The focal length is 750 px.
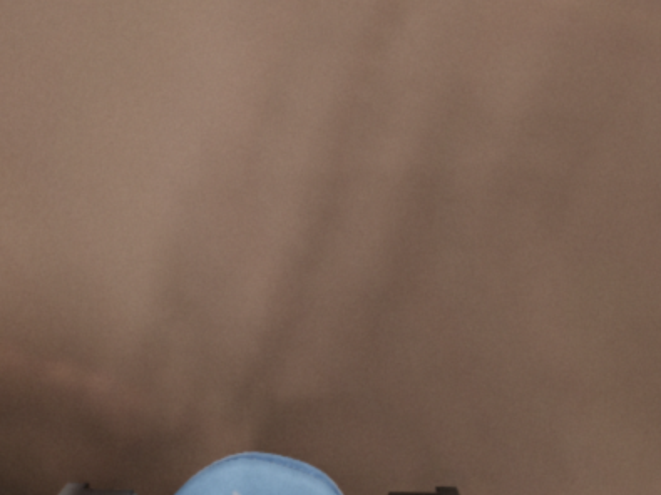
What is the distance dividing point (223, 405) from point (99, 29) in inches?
4.32

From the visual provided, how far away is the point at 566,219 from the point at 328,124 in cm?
7.1

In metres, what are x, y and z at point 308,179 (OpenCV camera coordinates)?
(-0.006, -0.019, 0.208)

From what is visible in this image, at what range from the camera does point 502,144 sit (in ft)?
0.679

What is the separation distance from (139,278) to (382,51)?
0.092 metres

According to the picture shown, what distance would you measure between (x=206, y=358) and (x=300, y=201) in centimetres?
5.3

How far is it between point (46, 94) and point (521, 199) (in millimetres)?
133

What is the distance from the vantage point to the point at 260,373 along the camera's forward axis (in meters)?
0.215

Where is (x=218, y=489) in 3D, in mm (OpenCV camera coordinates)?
(-23, 50, 152)

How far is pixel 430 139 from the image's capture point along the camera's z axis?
20.7cm

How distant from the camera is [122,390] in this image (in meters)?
0.215

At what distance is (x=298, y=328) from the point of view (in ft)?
0.699

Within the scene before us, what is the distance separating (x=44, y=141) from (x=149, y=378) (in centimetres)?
7.3

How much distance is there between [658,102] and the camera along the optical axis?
0.205 metres

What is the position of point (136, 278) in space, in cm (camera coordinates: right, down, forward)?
(-5.5, 0.9, 21.1)

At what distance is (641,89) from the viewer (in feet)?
0.673

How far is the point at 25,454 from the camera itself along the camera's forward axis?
8.57 inches

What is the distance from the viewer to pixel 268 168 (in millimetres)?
208
